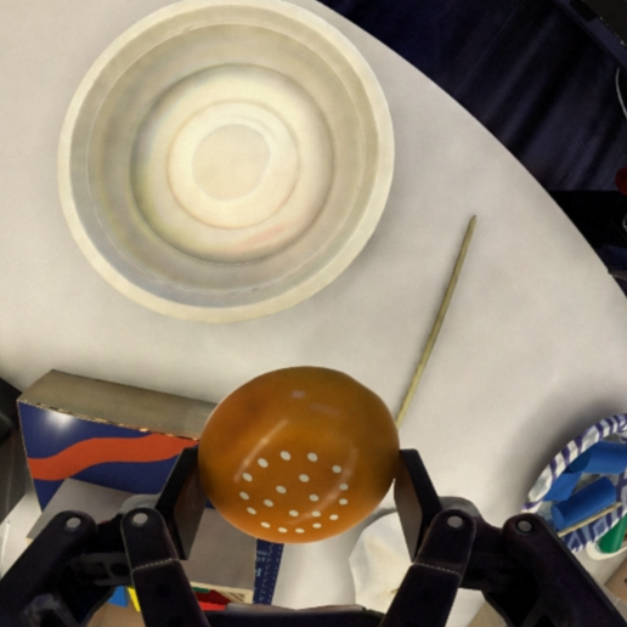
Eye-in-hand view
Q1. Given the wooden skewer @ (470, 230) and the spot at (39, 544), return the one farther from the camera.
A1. the wooden skewer @ (470, 230)

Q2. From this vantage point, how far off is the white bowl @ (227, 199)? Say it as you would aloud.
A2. two hundred thirteen millimetres

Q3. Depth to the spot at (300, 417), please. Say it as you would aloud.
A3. one hundred fifteen millimetres

